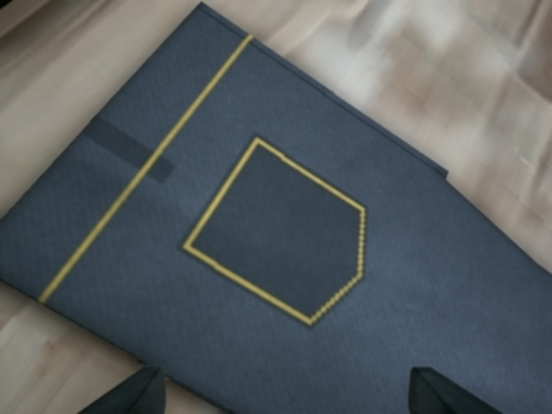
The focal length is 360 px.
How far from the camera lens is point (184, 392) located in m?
0.14

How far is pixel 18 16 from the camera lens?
0.17m

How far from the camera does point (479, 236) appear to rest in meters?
0.19

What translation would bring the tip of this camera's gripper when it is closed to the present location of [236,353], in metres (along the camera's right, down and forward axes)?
(-0.018, 0.021, 0.070)

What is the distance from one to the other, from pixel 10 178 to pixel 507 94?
286 millimetres

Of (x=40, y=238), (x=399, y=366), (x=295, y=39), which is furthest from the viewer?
(x=295, y=39)

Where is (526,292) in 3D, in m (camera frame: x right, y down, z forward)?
(0.133, 0.045, 0.191)

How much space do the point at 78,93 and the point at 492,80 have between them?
0.25 meters

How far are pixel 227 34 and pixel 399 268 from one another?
0.14 meters

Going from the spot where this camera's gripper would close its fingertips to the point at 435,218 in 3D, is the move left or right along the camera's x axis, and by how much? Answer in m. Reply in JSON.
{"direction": "right", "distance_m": 0.081}

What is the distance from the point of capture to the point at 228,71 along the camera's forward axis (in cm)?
17.7

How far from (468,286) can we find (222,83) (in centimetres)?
15.9

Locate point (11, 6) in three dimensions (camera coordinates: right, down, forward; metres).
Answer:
(-0.121, -0.092, 0.166)

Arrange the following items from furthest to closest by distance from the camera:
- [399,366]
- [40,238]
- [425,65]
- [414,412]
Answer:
[425,65], [399,366], [40,238], [414,412]

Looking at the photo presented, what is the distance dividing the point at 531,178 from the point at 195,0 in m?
0.23

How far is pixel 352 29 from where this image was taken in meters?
0.22

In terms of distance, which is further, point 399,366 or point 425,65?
point 425,65

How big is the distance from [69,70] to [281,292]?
139 mm

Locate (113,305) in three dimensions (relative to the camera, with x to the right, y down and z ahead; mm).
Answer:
(-62, 37, 137)

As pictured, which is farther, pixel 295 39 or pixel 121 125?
pixel 295 39

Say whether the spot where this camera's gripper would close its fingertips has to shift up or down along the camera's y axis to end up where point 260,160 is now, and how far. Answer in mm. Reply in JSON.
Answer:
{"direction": "up", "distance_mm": 60}

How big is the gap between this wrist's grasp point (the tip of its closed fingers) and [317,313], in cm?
8.5

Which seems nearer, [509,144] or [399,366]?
[399,366]

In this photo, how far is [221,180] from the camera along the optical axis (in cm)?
16.1

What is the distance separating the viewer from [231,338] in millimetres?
145

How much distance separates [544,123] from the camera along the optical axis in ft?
0.80

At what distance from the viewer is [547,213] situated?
222 millimetres
